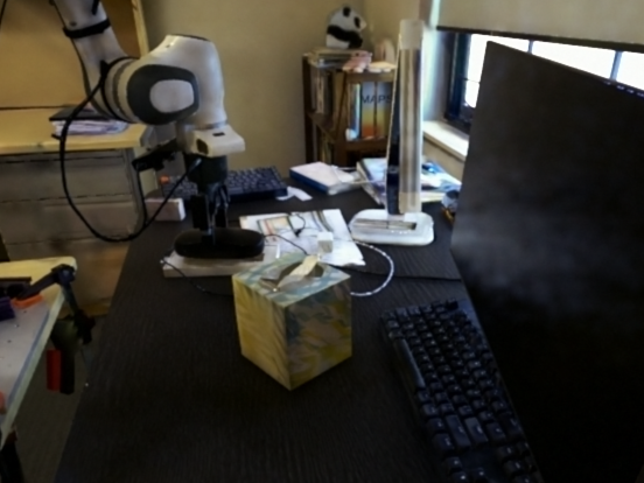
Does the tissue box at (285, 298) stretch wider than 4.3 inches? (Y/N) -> Y
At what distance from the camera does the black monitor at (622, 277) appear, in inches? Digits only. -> 13.0
